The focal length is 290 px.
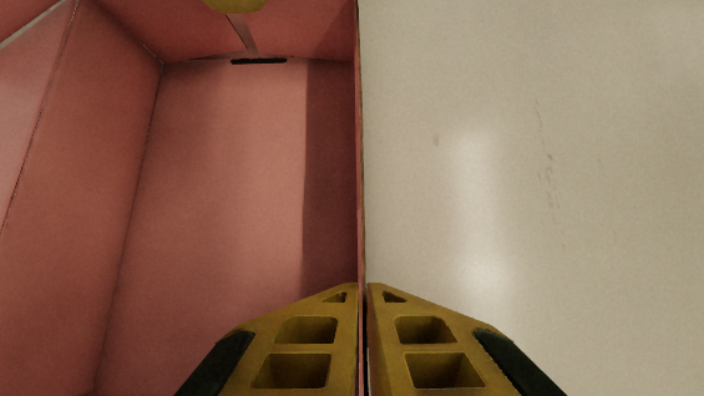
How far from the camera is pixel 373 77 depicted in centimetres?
15.4

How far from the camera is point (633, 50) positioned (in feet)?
0.540

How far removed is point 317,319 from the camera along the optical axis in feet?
0.205

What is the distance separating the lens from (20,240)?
0.086 meters

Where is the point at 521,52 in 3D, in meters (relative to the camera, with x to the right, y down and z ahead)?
(0.094, -0.080, 0.162)

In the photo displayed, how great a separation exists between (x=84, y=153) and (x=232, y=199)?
0.175 ft

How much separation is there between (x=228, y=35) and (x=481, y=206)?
0.141 metres

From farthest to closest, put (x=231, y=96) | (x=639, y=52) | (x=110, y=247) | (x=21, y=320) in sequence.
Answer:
(x=639, y=52) > (x=231, y=96) > (x=110, y=247) > (x=21, y=320)

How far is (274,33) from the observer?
0.128 metres

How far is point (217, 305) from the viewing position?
0.110 meters

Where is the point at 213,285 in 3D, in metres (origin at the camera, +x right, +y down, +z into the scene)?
(-0.055, 0.035, 0.112)

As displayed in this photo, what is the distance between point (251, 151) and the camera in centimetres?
13.0

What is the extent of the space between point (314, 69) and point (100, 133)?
93 millimetres

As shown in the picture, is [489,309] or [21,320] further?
[489,309]

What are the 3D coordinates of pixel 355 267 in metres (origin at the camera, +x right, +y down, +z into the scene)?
(0.001, 0.028, 0.114)

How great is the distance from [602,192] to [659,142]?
0.046 metres

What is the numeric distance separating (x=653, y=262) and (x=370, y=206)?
0.133 metres

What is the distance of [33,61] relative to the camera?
0.106 meters

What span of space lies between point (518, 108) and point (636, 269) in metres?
0.093

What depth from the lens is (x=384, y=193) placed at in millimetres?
136

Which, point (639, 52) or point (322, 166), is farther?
point (639, 52)

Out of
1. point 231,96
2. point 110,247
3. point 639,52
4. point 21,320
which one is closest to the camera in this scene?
point 21,320

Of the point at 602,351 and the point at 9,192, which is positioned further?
the point at 602,351
